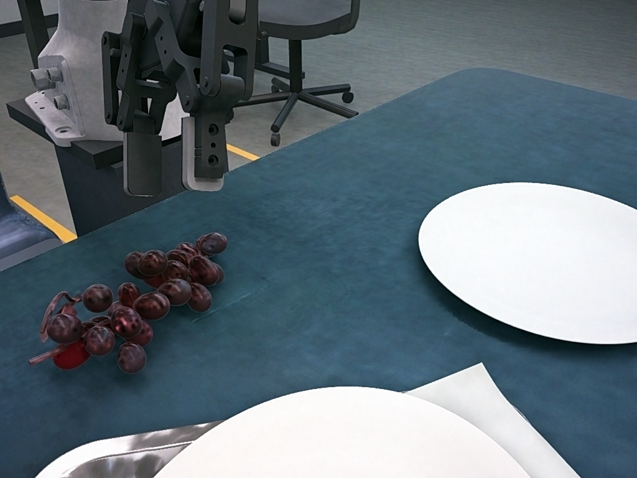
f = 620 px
[request] Find the depth of the dark red grapes at pixel 76,353.
[reply] 35.3 centimetres
[request] Measure the dark red grapes at pixel 76,353 to the white plate at pixel 588,241, straight line.
[reply] 38.7 centimetres
[request] If you stretched a string from point 339,213 straight to point 578,234, how long would it be?
[reply] 19.8 centimetres
[request] Calculate the distance from point 394,267 to point 256,292.
[reply] 10.7 centimetres
[request] Which is at less depth: point 265,188 or point 256,292?
[reply] point 256,292
[request] From the camera's point of view, is point 269,307 more than 90 centimetres away?
[reply] no
[request] Which is more close to camera, point 339,213 or point 604,272?
[reply] point 604,272
[request] Distance of the white plate at pixel 588,241 from the lens?
[reply] 49.6 centimetres
